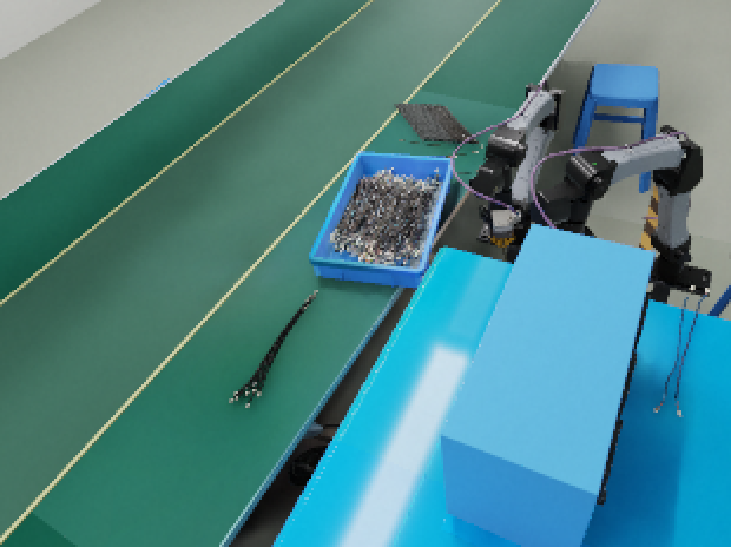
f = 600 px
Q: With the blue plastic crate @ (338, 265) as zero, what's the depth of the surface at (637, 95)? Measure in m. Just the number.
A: 0.88
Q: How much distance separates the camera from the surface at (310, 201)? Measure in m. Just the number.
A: 1.72
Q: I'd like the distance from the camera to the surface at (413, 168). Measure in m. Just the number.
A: 1.70
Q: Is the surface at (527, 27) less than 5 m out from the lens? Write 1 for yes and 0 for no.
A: 1
